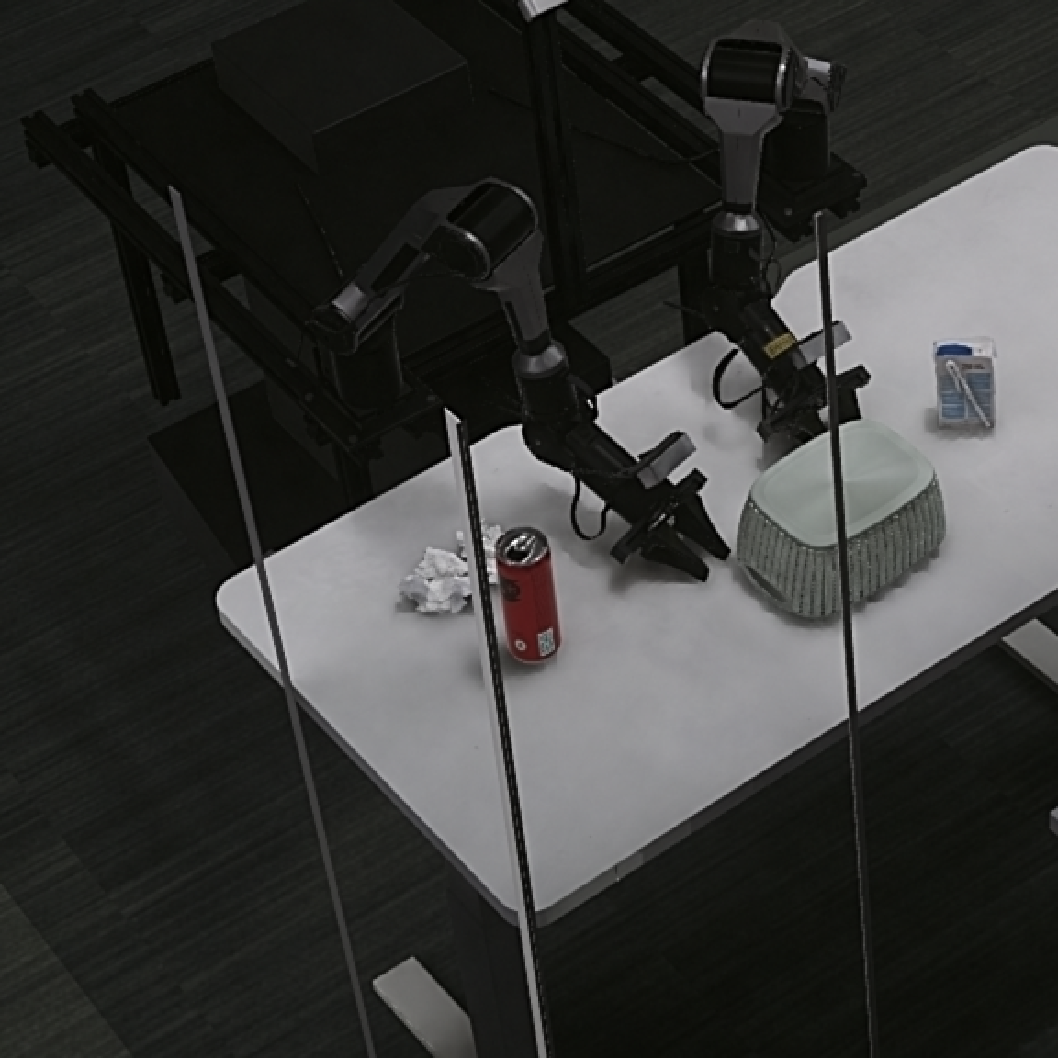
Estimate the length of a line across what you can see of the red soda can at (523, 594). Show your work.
Physical size ~ 5.7 cm
Edges: (499, 598), (555, 591)
Size in pixels = sqrt((555 - 499)**2 + (598 - 591)**2) = 56 px
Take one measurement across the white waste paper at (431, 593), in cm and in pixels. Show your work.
Physical size ~ 7.2 cm
Edges: (400, 593), (466, 595)
Size in pixels = sqrt((466 - 400)**2 + (595 - 593)**2) = 66 px
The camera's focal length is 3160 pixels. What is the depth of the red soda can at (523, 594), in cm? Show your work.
Depth = focal length * physical size / size in pixels = 3160 * 5.7 / 56 = 321.6 cm
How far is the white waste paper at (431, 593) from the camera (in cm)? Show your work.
Depth = focal length * physical size / size in pixels = 3160 * 7.2 / 66 = 344.7 cm
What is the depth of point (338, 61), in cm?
400.0
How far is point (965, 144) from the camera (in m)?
5.129
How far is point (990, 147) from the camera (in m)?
5.117
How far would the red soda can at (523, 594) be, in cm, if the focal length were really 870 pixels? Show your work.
Depth = focal length * physical size / size in pixels = 870 * 5.7 / 56 = 88.6 cm
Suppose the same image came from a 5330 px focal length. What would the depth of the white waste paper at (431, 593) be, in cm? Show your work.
Depth = focal length * physical size / size in pixels = 5330 * 7.2 / 66 = 581.5 cm
